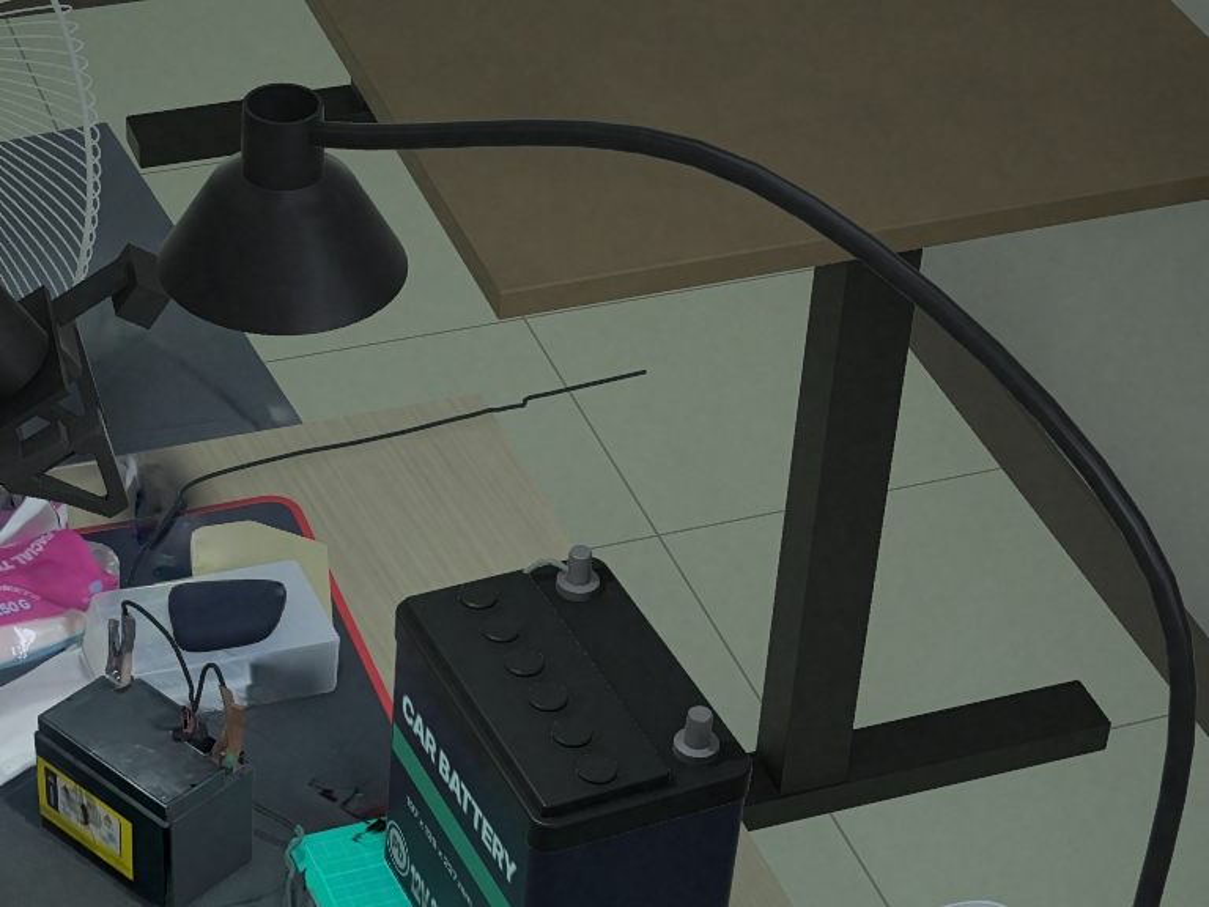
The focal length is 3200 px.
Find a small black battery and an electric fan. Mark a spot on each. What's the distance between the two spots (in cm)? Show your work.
Small black battery: pixel (183, 819), depth ≈ 179.0 cm
Electric fan: pixel (57, 8), depth ≈ 203.2 cm
Difference across the image ≈ 50.0 cm
Depth difference = 203.2 - 179.0 = 24.2 cm
Distance = √(difference across the image² + depth difference²) = √(50.0² + 24.2²) = 55.5 cm
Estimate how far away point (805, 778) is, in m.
3.063
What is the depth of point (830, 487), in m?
2.843
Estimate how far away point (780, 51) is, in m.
2.806
